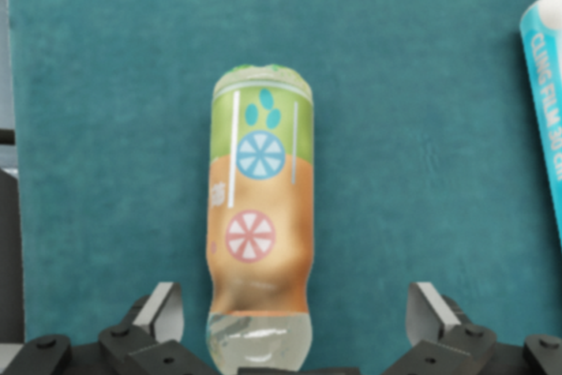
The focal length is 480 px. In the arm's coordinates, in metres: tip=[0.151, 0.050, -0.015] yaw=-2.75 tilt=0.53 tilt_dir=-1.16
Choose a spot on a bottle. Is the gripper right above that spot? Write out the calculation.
Bottle: at (270, 323)
Spot straight below the gripper: (293, 312)
Offset right in the image ≈ -0.012 m
Offset up in the image ≈ -0.006 m
Image right, in the arm's axes = (cos(yaw), sin(yaw)) = (cos(-2.75), sin(-2.75)) = (-0.924, -0.382)
Image up, in the arm's axes = (-sin(yaw), cos(yaw)) = (0.382, -0.924)
Move = offset right × image right + offset up × image up = -0.012 × (-0.924, -0.382) + (-0.006) × (0.382, -0.924) = (0.009, 0.010) m
Goal = tip + move = (0.151, 0.050) + (0.009, 0.010) = (0.160, 0.060) m
Length of the move = √(0.009² + 0.010²) = 0.013 m
Lined up (within 0.02 m)? 0.013 < 0.02, so yes
